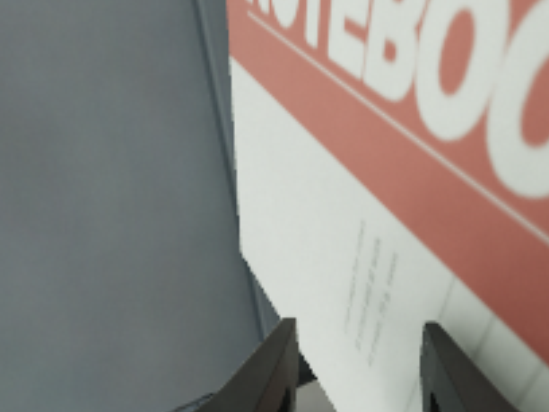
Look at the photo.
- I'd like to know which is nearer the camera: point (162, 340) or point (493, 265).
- Point (493, 265) is the nearer one.
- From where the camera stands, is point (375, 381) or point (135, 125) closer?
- Point (375, 381) is in front.
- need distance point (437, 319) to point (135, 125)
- It comes to 7.7 in.
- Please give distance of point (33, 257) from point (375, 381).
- It comes to 7.4 in.
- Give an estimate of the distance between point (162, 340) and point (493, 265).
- The distance is about 9.4 in.
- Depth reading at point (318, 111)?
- Roughly 4.9 in from the viewpoint.
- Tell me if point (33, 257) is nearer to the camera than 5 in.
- No
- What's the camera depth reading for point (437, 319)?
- Depth: 3.8 in.
